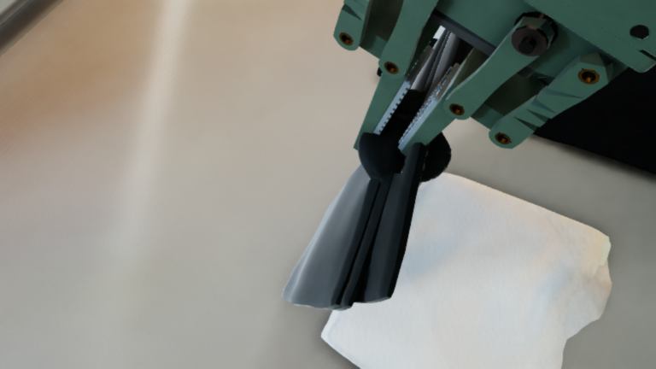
Compute the depth of the surface at (190,256) in camera coordinates. Report lengths in inches.
Answer: About 16.1 inches.
Tell me if the surface at (59,129) is farther away than the surface at (283,286). Return a boolean.
Answer: True
Distance of the surface at (65,154) from the lens, in inches?
Answer: About 18.8 inches.
